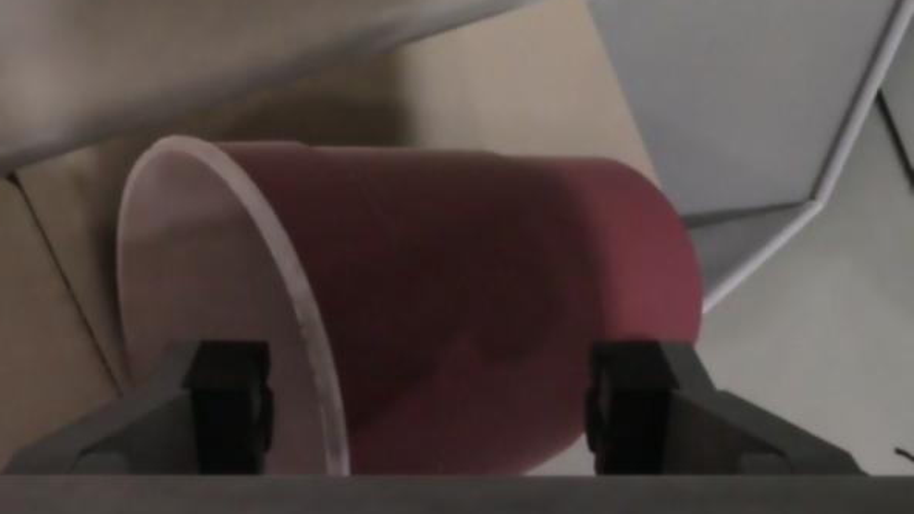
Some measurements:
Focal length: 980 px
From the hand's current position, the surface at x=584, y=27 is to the right.
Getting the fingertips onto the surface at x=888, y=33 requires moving 0.14 metres to the right, 0.02 metres up and 0.16 metres forward.
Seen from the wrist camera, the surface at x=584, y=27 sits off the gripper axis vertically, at 0.03 metres up.
